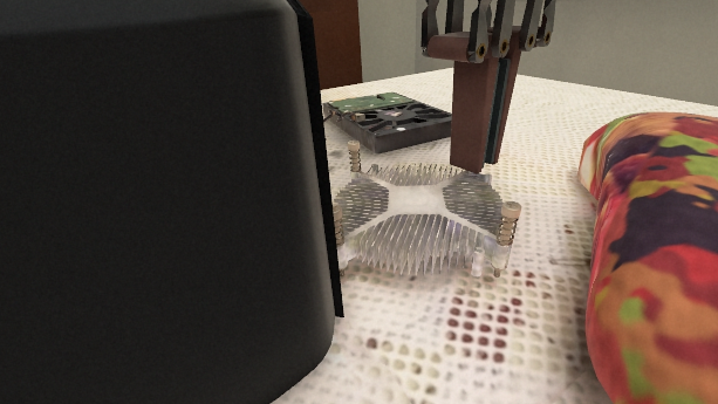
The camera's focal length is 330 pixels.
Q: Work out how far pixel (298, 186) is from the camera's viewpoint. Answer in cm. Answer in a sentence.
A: It's 9.4 cm away.
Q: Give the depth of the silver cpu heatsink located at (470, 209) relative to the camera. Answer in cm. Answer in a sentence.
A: The camera is 16.8 cm from the silver cpu heatsink located at (470, 209).
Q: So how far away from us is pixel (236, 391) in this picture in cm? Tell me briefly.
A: Close to 10.6 cm.
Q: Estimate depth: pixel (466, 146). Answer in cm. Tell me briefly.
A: 19.2 cm from the camera.
